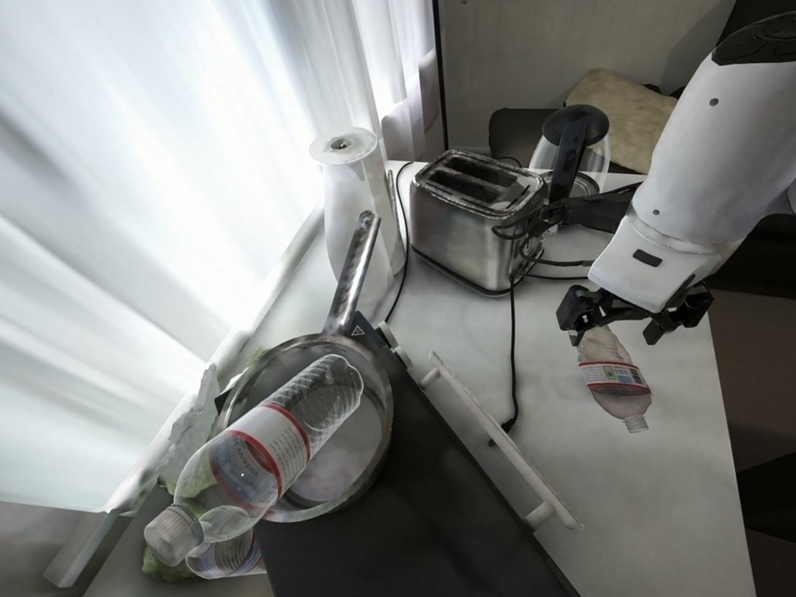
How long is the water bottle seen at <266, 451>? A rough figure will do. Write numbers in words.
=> sixteen centimetres
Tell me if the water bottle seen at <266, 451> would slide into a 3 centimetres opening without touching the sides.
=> nope
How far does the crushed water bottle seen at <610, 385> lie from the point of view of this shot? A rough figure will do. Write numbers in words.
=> fifty centimetres
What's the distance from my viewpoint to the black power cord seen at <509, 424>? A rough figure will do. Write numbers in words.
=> fifty-one centimetres
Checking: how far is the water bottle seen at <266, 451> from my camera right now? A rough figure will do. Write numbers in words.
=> twenty-three centimetres
